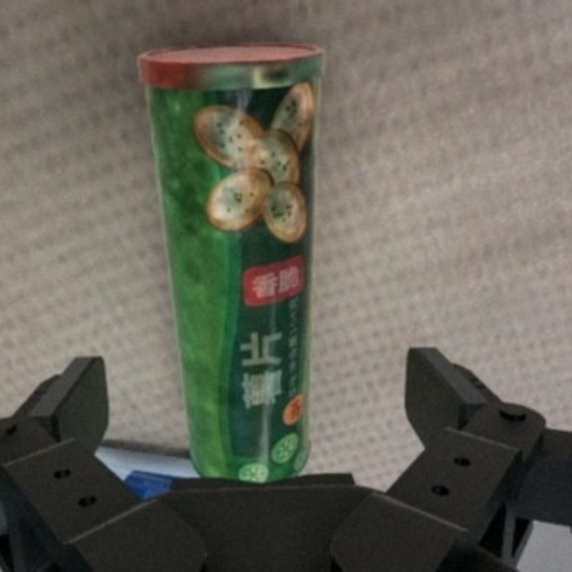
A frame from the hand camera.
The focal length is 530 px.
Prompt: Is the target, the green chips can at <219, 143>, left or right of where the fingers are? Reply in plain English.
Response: It's left for the green chips can at <219, 143>.

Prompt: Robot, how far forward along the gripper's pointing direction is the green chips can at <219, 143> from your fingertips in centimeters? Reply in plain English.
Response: About 4.7cm along the axis.

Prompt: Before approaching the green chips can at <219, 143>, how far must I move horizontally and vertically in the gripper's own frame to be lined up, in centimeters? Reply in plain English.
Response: The sideways and vertical offset from the gripper's axis to the green chips can at <219, 143> is 1.2cm to the left and 6.7cm up.

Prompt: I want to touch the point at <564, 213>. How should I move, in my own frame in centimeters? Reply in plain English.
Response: 16.3cm to the right, 3.2cm up and 12.8cm forward from the fingertips.

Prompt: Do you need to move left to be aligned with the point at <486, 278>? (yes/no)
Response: No.

